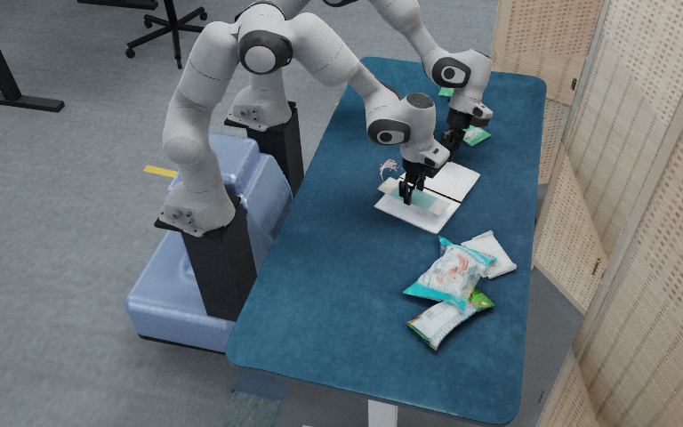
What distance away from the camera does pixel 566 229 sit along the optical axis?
2344 mm

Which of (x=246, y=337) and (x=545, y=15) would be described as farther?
(x=545, y=15)

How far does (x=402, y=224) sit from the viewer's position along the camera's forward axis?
1822mm

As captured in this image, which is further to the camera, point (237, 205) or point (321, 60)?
point (237, 205)

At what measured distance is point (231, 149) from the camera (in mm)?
2043

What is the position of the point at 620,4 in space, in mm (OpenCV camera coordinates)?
(801, -599, 1815)

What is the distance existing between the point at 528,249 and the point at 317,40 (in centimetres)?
81.4

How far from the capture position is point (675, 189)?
123.6cm

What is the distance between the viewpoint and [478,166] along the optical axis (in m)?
1.985

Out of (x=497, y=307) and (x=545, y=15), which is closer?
(x=497, y=307)

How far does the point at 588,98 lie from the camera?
2049mm

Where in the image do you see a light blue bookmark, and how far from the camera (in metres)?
(422, 201), 1.820 metres

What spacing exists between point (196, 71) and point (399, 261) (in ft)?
2.377

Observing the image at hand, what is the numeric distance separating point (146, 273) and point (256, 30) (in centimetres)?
122.6

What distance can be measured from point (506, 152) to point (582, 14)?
716 millimetres

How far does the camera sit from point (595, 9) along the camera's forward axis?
7.627 feet

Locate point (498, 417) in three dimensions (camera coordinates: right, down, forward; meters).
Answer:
(0.348, 0.452, 1.400)

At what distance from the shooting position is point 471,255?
1.678 m
